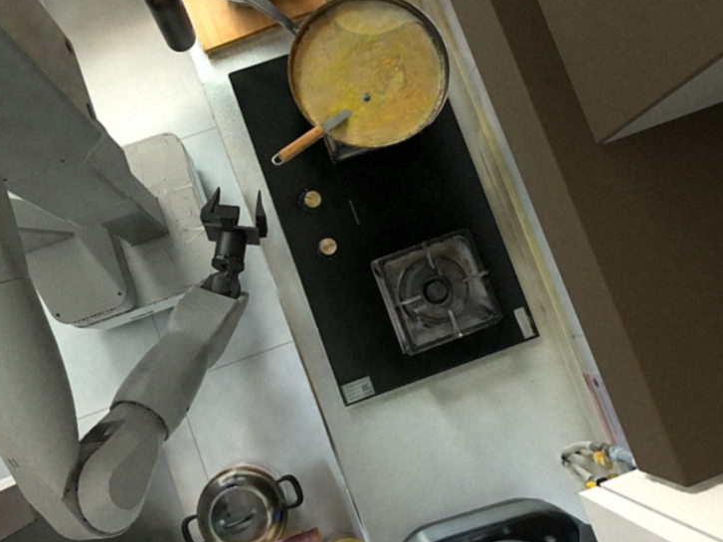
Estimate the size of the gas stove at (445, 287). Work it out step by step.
Actual size ≈ 21.2 cm
Edges: (392, 307), (489, 271)
Apparent size = √((489 − 392)² + (307 − 271)²) = 103 px
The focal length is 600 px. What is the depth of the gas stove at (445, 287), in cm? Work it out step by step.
Depth = focal length × actual size / apparent size = 600 × 21.2 / 103 = 123.5 cm
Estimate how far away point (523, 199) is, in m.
1.26
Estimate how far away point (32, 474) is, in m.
0.70
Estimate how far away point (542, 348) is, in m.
1.31
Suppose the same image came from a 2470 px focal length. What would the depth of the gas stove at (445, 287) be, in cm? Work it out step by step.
Depth = focal length × actual size / apparent size = 2470 × 21.2 / 103 = 508.4 cm
